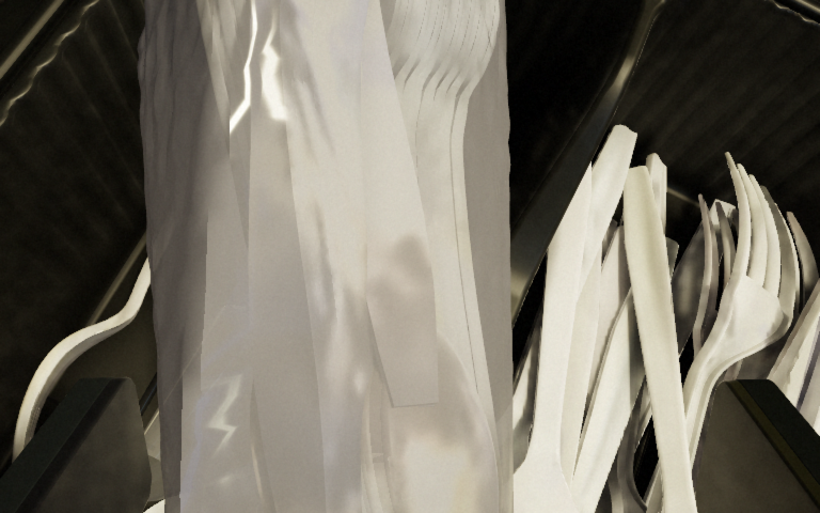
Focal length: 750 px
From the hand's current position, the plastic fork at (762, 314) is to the right.
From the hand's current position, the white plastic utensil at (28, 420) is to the left.
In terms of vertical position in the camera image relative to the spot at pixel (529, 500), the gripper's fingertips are further up.
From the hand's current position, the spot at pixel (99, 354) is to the left.
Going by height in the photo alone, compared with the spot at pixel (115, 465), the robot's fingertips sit higher.
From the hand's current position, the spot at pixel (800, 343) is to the right.
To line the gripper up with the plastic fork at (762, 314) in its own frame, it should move 90 millimetres right and 23 millimetres down.
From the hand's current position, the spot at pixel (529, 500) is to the right.
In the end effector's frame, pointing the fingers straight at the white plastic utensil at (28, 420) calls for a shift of 89 millimetres left and 34 millimetres down.
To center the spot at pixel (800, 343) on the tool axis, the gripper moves 98 millimetres right and 28 millimetres down.
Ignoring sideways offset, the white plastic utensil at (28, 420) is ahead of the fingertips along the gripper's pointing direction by 43 millimetres.
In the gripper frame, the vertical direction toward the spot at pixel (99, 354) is down.
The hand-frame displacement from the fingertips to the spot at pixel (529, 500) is 27 millimetres right, 58 millimetres down and 45 millimetres forward.
